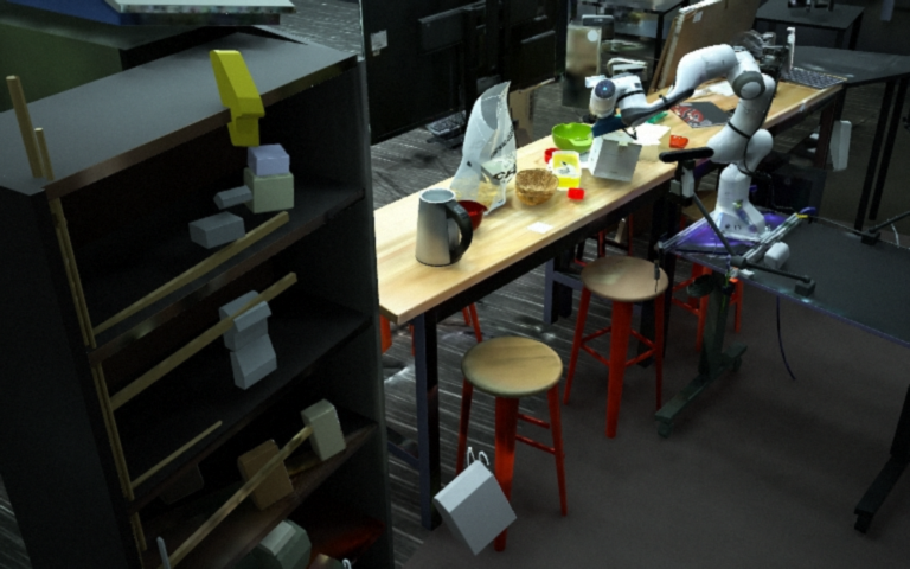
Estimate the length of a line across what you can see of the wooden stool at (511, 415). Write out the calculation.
Physical size ≈ 51.0 cm
Endpoints: (511, 336), (511, 488)
Apparent size = 488 − 336 = 152 px
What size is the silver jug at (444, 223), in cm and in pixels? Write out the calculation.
Physical size ≈ 25.2 cm
Endpoints: (442, 266), (447, 188)
Apparent size = √((447 − 442)² + (266 − 188)²) = 78 px
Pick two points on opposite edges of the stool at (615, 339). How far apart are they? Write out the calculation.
Physical size ≈ 72.8 cm
Endpoints: (610, 437), (620, 256)
Apparent size = √((620 − 610)² + (437 − 256)²) = 181 px
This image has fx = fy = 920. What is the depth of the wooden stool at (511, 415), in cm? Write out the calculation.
Distance = focal length × physical size ÷ apparent size = 920 × 51.0 ÷ 152 = 308.7 cm
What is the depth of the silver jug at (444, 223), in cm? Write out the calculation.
Distance = focal length × physical size ÷ apparent size = 920 × 25.2 ÷ 78 = 297.2 cm
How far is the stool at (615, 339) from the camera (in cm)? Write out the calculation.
Distance = focal length × physical size ÷ apparent size = 920 × 72.8 ÷ 181 = 370.0 cm
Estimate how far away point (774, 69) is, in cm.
434.6
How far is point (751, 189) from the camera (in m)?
3.77
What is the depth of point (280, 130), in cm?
239.5
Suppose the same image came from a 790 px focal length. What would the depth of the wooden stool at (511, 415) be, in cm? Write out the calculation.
Distance = focal length × physical size ÷ apparent size = 790 × 51.0 ÷ 152 = 265.1 cm
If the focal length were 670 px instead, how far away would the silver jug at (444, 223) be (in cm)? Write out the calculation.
Distance = focal length × physical size ÷ apparent size = 670 × 25.2 ÷ 78 = 216.5 cm
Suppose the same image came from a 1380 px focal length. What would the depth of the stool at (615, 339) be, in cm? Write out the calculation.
Distance = focal length × physical size ÷ apparent size = 1380 × 72.8 ÷ 181 = 555.0 cm
